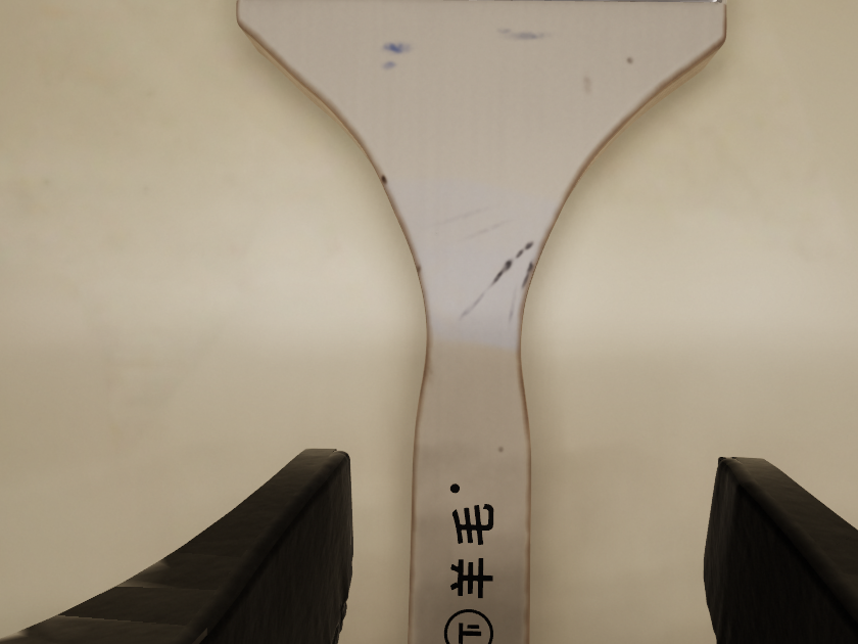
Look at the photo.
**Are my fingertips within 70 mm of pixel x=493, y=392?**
Yep.

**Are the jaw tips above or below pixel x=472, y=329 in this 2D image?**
Below.

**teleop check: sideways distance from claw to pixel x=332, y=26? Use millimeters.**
left: 38

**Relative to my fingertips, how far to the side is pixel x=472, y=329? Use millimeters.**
left: 10

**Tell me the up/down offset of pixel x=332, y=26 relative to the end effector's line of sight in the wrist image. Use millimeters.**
up: 63

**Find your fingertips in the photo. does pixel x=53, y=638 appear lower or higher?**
Lower.

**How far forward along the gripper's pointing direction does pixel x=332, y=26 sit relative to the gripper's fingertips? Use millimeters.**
63

